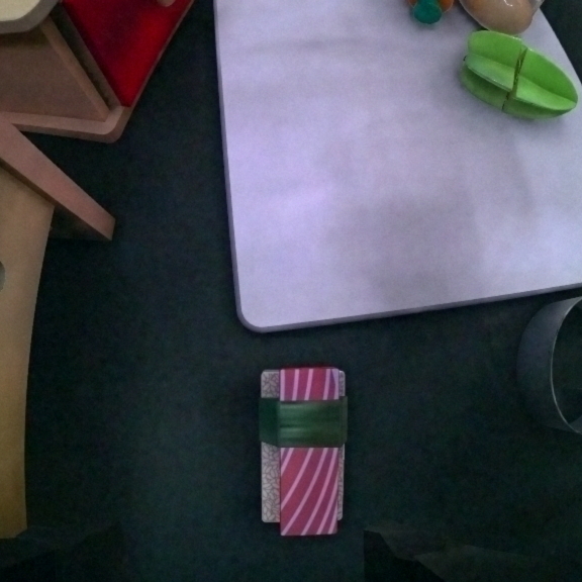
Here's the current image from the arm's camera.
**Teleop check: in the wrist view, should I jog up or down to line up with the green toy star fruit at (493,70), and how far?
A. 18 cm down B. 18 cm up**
B

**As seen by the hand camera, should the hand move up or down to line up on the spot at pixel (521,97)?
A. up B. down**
A

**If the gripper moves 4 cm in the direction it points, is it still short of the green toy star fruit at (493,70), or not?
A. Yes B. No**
A

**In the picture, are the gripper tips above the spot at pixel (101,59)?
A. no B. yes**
A

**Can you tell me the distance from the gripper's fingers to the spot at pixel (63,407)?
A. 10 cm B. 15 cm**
B

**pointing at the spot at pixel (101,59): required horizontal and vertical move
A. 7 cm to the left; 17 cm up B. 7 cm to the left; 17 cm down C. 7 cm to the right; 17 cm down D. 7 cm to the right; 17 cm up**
A

